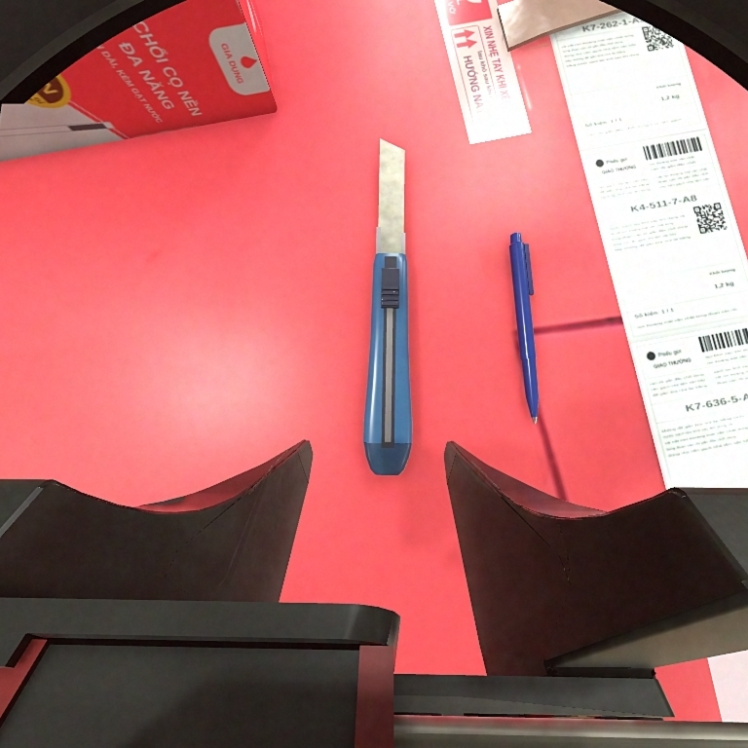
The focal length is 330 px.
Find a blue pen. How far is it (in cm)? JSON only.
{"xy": [522, 294], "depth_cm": 22.9}
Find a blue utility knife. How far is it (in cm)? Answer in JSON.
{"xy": [393, 430], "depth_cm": 21.1}
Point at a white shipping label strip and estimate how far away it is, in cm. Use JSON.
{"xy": [700, 433], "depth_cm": 22.8}
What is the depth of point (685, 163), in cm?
24.8
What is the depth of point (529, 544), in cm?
6.8
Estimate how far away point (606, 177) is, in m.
0.247
